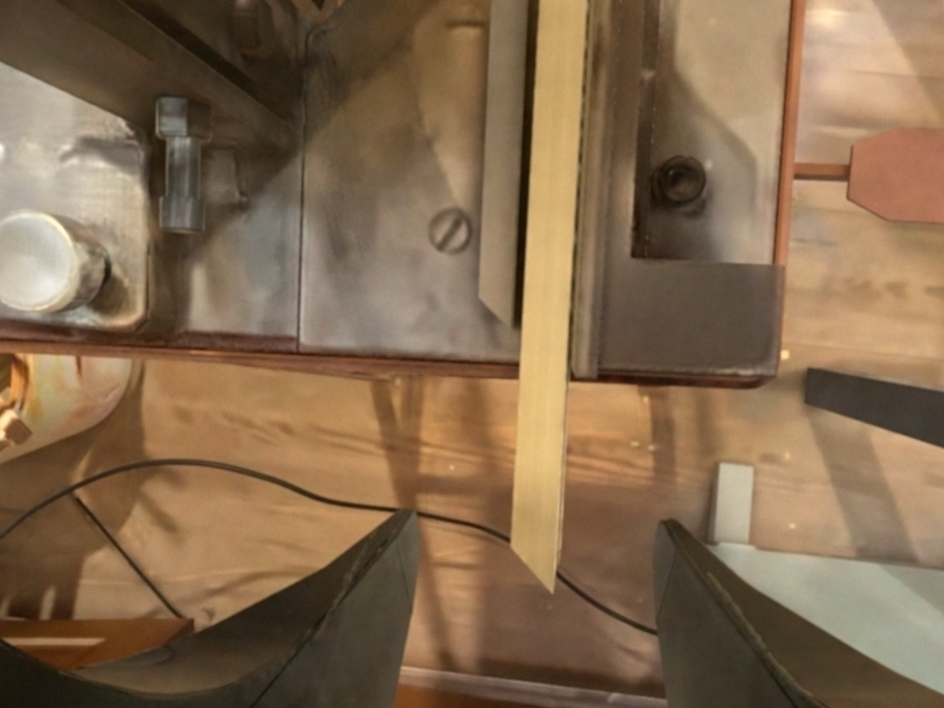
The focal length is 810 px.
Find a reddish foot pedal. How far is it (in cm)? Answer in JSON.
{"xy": [885, 169], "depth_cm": 73.0}
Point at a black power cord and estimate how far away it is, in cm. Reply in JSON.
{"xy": [79, 485], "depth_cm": 90.3}
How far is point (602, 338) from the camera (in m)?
0.191
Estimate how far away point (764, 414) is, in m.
1.162
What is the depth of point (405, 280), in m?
0.229
